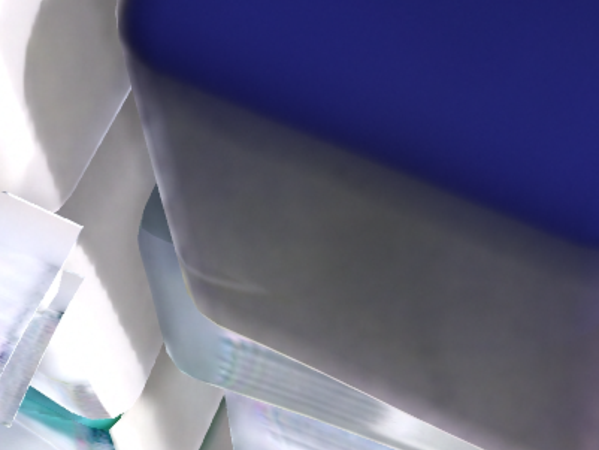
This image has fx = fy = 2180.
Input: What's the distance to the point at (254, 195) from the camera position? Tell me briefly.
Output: Depth: 14 inches.
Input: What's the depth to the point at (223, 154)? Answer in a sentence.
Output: The depth is 14 inches.
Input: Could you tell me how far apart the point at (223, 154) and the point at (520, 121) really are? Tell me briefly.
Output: Best guess: 2 inches.
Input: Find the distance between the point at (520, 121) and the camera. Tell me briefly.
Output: Roughly 13 inches from the viewpoint.
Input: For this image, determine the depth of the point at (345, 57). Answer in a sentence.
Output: It's 13 inches away.
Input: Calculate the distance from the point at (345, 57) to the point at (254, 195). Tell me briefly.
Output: Somewhere around 2 inches.
